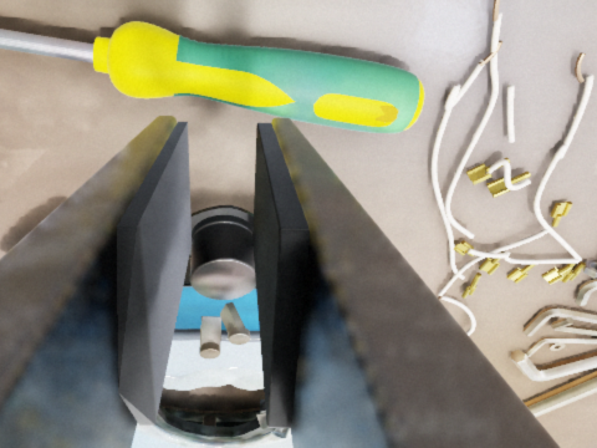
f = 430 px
- required lateral move for the hex key at (x=593, y=319): right
- finger alignment to the white wire harness at (x=564, y=274): right: 18.3 centimetres; down: 9.3 centimetres
- remaining stroke from the fingertips to the white wire harness at (x=564, y=274): 11.0 centimetres
